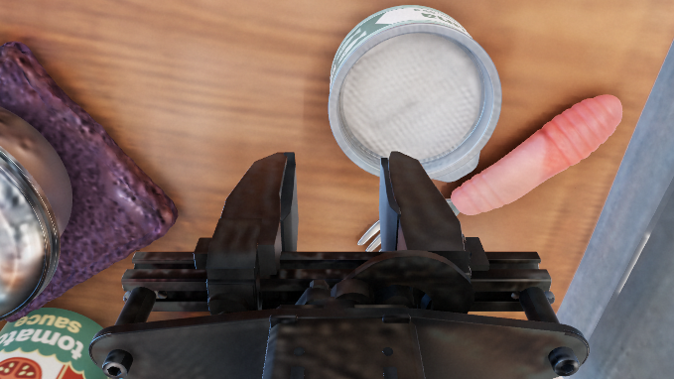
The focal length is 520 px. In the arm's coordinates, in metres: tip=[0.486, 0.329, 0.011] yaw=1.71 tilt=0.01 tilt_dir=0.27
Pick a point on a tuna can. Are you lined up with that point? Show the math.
Tuna can: at (426, 107)
Going straight down, the gripper lands at: (338, 129)
Error right in the image ≈ 0.035 m
Error up in the image ≈ 0.005 m
Image right, in the arm's axes = (cos(yaw), sin(yaw)) = (cos(1.71), sin(1.71)) = (-0.139, 0.990)
Image up, in the arm's axes = (-sin(yaw), cos(yaw)) = (-0.990, -0.139)
Move = error right × image right + error up × image up = 0.035 × (-0.139, 0.990) + 0.005 × (-0.990, -0.139) = (-0.010, 0.034) m
New position = tip + move = (0.486, 0.329) + (-0.010, 0.034) = (0.476, 0.363) m
Length of the move = √((-0.010)² + 0.034²) = 0.035 m
Lined up (within 0.02 m)? 0.035 ≥ 0.02, so no
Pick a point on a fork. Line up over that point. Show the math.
Fork: at (505, 179)
Going straight down, the gripper lands at: (338, 129)
Error right in the image ≈ 0.073 m
Error up in the image ≈ -0.030 m
Image right, in the arm's axes = (cos(yaw), sin(yaw)) = (cos(1.71), sin(1.71)) = (-0.139, 0.990)
Image up, in the arm's axes = (-sin(yaw), cos(yaw)) = (-0.990, -0.139)
Move = error right × image right + error up × image up = 0.073 × (-0.139, 0.990) + (-0.030) × (-0.990, -0.139) = (0.020, 0.076) m
New position = tip + move = (0.486, 0.329) + (0.020, 0.076) = (0.506, 0.405) m
Length of the move = √(0.020² + 0.076²) = 0.079 m
Lined up already (within 0.02 m)? 0.079 ≥ 0.02, so no
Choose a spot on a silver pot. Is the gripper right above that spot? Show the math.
Silver pot: at (53, 192)
Going straight down, the gripper lands at: (338, 129)
Error right in the image ≈ -0.118 m
Error up in the image ≈ -0.031 m
Image right, in the arm's axes = (cos(yaw), sin(yaw)) = (cos(1.71), sin(1.71)) = (-0.139, 0.990)
Image up, in the arm's axes = (-sin(yaw), cos(yaw)) = (-0.990, -0.139)
Move = error right × image right + error up × image up = -0.118 × (-0.139, 0.990) + (-0.031) × (-0.990, -0.139) = (0.047, -0.113) m
New position = tip + move = (0.486, 0.329) + (0.047, -0.113) = (0.533, 0.216) m
Length of the move = √(0.047² + (-0.113)²) = 0.122 m
Lined up (within 0.02 m)? 0.122 ≥ 0.02, so no
